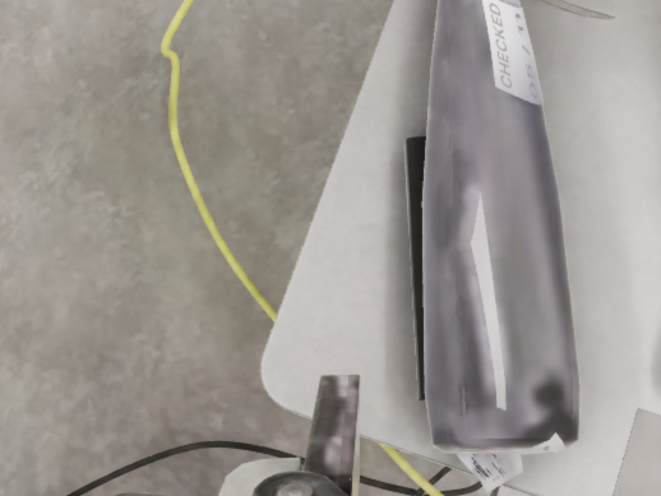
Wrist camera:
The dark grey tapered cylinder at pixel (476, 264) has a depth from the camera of 27.7 cm.
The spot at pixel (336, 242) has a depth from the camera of 32.9 cm.
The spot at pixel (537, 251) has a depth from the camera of 28.5 cm.
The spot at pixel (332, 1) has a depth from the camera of 117.1 cm.
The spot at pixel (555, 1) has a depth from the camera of 34.3 cm.
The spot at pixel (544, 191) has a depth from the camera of 29.2 cm.
